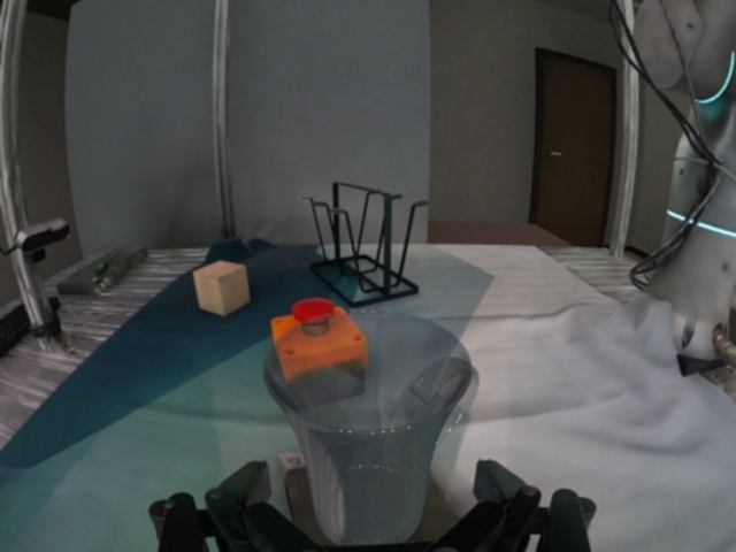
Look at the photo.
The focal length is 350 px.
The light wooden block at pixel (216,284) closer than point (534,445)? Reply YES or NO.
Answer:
NO
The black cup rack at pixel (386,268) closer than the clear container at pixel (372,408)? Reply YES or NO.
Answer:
NO
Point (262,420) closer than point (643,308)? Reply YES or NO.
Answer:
YES
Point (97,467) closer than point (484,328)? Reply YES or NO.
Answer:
YES
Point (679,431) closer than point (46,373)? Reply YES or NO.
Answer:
YES
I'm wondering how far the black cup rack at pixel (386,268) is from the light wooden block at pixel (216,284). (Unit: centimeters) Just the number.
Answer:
25.0
